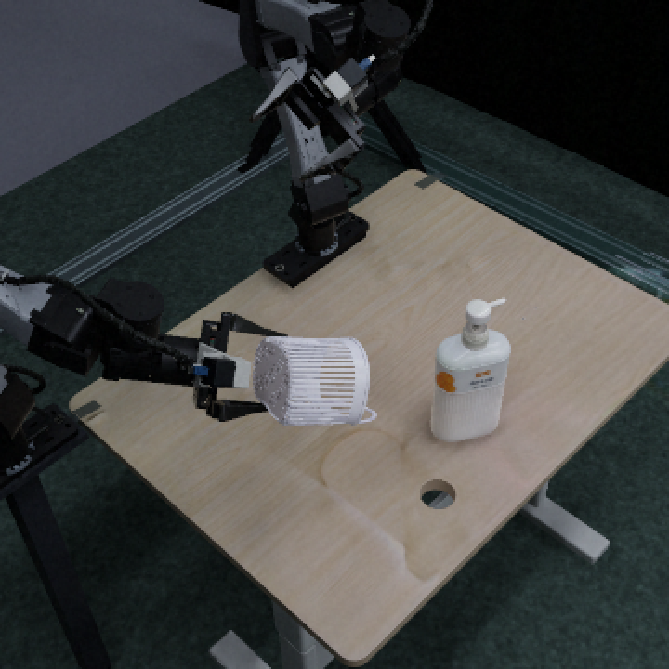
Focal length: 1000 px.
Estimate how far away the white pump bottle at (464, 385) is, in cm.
140.6
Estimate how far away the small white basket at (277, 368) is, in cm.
114.9
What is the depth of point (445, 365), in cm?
132.2
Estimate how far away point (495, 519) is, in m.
1.346
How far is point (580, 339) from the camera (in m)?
1.569
